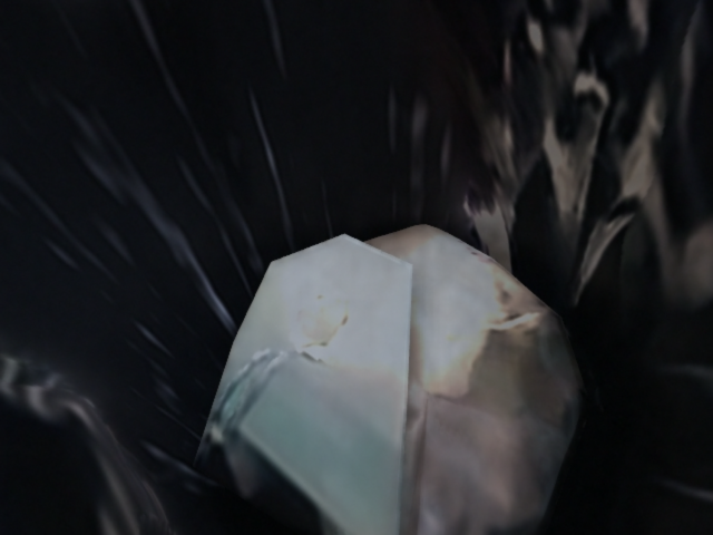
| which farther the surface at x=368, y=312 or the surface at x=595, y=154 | surface at x=368, y=312 |
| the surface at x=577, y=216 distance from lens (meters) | 0.142 |
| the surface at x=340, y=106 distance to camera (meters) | 0.170 |
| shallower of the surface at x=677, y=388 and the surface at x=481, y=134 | surface at x=677, y=388 |
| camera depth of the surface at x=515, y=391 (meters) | 0.139 |
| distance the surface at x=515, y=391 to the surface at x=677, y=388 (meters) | 0.046 |
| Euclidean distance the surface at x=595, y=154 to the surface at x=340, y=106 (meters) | 0.097 |
